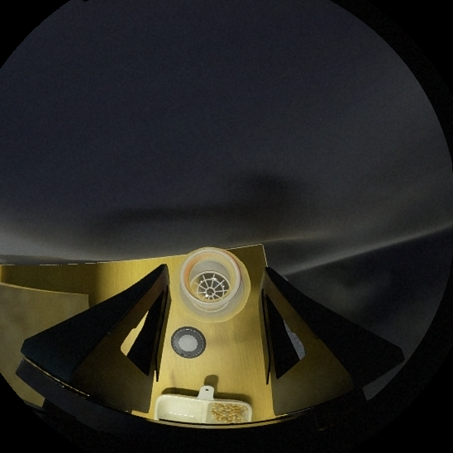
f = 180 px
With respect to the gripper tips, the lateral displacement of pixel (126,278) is sixteen centimetres left.
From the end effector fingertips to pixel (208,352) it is twenty-three centimetres.
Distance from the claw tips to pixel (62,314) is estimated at twenty-five centimetres.
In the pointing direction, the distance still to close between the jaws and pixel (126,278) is thirteen centimetres.
